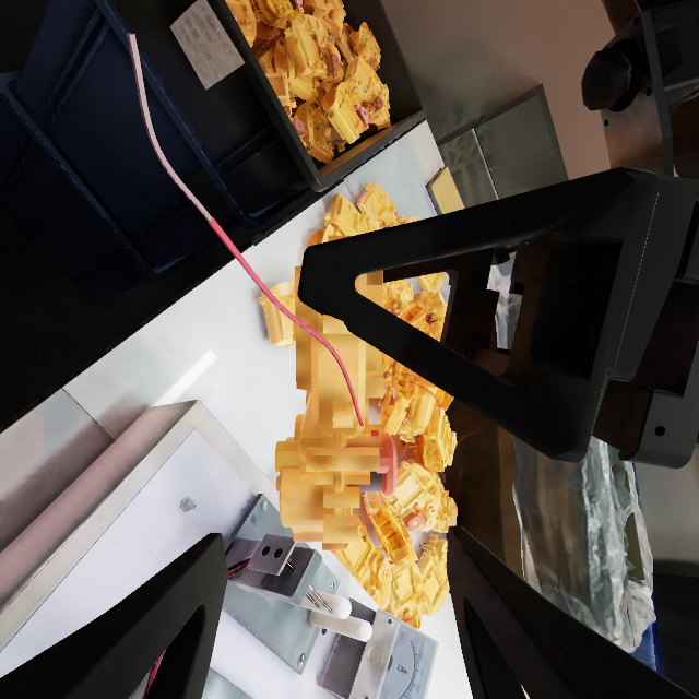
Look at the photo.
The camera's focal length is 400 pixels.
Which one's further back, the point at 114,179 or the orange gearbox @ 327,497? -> The point at 114,179.
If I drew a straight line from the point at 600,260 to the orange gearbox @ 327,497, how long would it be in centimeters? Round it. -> About 9 cm.
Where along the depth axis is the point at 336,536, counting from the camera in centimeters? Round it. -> About 11 cm.
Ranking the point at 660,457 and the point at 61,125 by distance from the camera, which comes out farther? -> The point at 61,125.
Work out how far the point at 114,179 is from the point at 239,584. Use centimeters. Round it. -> About 72 cm.
